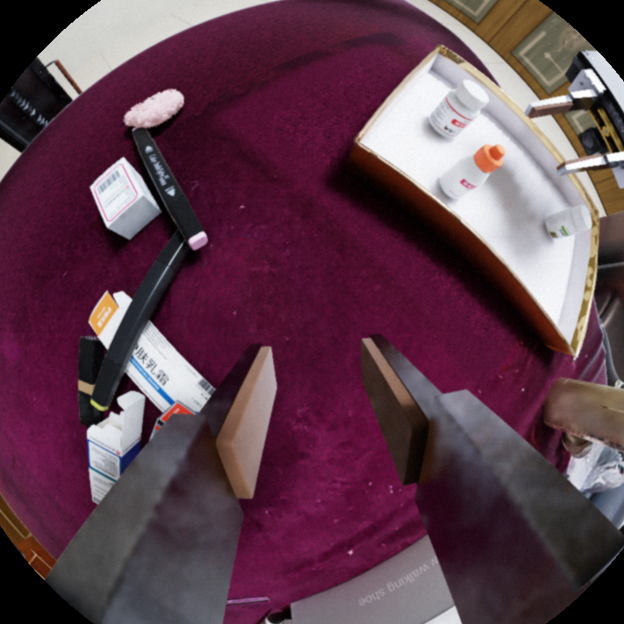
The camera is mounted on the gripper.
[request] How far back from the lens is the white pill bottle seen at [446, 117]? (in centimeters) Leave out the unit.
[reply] 17.7
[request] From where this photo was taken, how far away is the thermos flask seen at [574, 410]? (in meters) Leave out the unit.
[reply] 0.171
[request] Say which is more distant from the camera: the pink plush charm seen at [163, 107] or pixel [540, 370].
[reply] pixel [540, 370]
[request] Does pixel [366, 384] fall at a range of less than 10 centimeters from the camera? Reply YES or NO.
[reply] YES
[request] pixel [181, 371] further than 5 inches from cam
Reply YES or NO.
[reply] YES
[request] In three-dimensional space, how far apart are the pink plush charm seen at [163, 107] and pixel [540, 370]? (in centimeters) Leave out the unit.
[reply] 46.0
